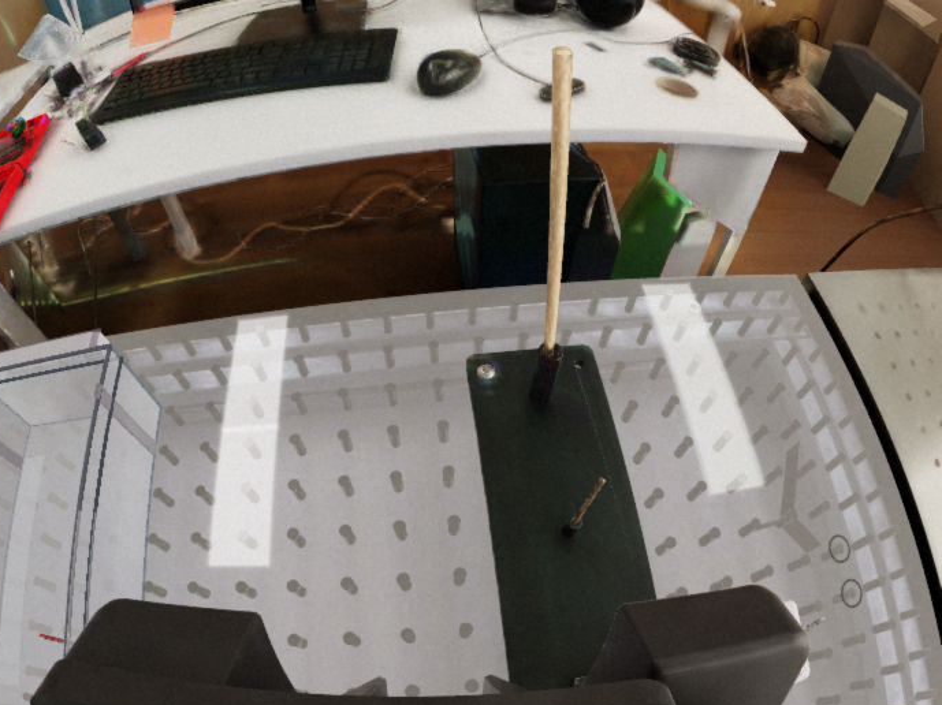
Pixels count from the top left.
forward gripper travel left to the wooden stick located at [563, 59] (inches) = 1.6
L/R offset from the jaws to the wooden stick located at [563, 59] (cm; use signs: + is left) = -3.5
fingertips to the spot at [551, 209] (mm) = 157
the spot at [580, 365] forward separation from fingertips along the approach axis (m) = 0.161
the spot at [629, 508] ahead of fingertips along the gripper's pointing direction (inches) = 3.7
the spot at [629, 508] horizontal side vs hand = right
